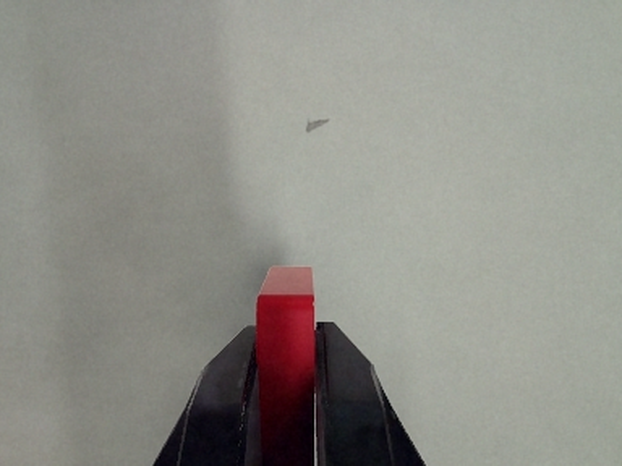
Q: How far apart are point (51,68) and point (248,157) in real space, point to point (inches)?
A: ~2.4 inches
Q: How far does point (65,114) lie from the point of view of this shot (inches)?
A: ~5.2 inches
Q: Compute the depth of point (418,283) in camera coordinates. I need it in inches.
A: ~5.5 inches
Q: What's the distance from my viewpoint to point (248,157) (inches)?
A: ~5.4 inches
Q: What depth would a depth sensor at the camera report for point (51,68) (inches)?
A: ~5.2 inches
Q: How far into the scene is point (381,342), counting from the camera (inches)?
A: ~5.6 inches
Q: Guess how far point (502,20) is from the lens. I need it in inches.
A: ~5.4 inches
